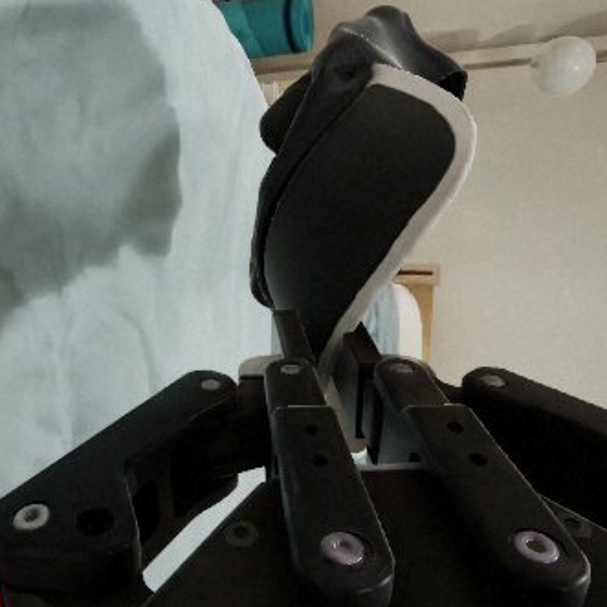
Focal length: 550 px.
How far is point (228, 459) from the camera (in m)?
0.12
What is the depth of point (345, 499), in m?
0.08
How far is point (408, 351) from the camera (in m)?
1.40
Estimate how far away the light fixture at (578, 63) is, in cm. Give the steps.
Actual span: about 13.3 cm
Opposite edges: (571, 36), (584, 84)
Span in the image = sqrt((584 - 571)^2 + (84 - 36)^2) = 50 px
Distance from the camera = focal length * actual span / span in the image = 550 * 13.3 / 50 = 146.3 cm
